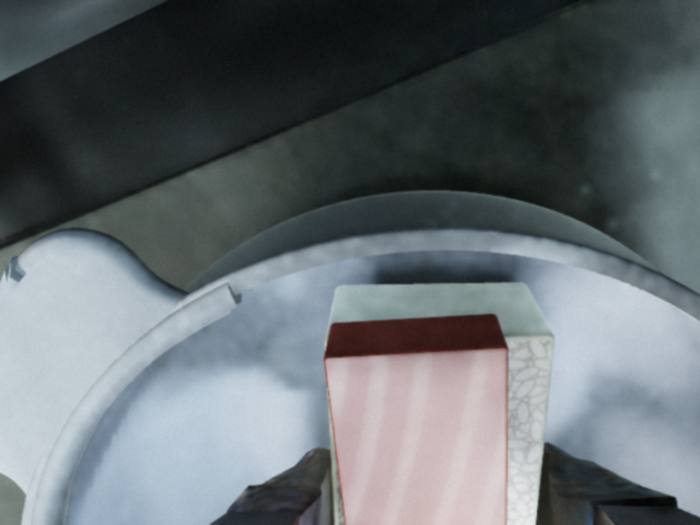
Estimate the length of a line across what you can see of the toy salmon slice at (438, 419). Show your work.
Real size ≈ 2.5 cm
Edges: (331, 419), (507, 419)
Size in pixels = 507 − 331 = 176 px
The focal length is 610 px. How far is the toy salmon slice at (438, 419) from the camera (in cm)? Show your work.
Depth = focal length × real size / size in pixels = 610 × 2.5 / 176 = 8.7 cm
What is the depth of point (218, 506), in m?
0.134
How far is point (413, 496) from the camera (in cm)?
9.1
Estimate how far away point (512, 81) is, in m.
0.113
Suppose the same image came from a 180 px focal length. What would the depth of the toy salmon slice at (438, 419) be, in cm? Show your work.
Depth = focal length × real size / size in pixels = 180 × 2.5 / 176 = 2.6 cm
